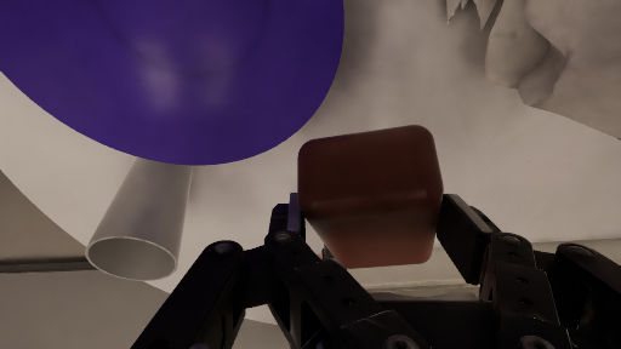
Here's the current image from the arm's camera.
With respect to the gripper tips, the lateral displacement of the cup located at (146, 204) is 6 in left.
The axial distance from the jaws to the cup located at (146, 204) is 4 in.
